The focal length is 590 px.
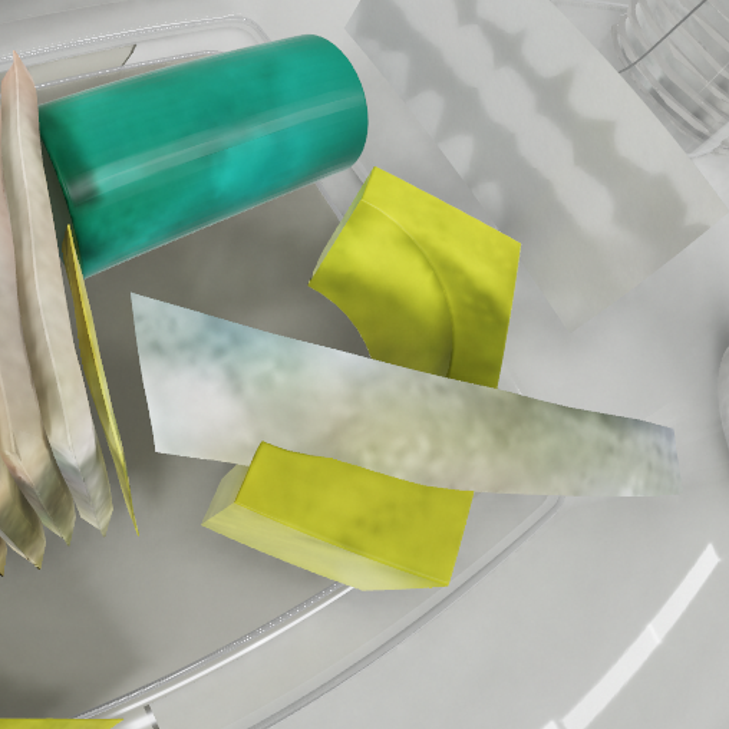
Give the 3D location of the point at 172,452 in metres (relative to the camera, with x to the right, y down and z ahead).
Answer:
(-0.022, 0.011, 0.065)

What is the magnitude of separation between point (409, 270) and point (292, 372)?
0.103 feet

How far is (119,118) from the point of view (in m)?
0.08

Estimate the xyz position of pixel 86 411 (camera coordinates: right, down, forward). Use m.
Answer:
(-0.031, 0.006, 0.061)

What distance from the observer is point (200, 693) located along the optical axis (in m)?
0.08

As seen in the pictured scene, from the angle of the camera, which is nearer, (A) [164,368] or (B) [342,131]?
(A) [164,368]

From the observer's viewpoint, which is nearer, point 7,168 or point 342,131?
point 7,168

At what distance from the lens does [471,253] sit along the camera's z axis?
0.09m

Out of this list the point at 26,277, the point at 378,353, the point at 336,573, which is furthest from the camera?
the point at 378,353

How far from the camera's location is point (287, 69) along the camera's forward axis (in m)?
0.09

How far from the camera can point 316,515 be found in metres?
0.07

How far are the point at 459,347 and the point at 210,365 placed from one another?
36 millimetres

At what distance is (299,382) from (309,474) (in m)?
0.01

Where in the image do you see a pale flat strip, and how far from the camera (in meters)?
(203,414), 0.068 meters

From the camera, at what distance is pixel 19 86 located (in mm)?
69

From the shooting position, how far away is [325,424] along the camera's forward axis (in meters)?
0.07

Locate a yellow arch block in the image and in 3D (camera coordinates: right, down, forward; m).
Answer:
(419, 281), at (0.009, -0.013, 0.093)

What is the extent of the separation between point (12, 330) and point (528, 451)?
6.8 centimetres

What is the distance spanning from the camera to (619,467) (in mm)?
87

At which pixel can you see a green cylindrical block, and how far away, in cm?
(195,124), 8.3 cm
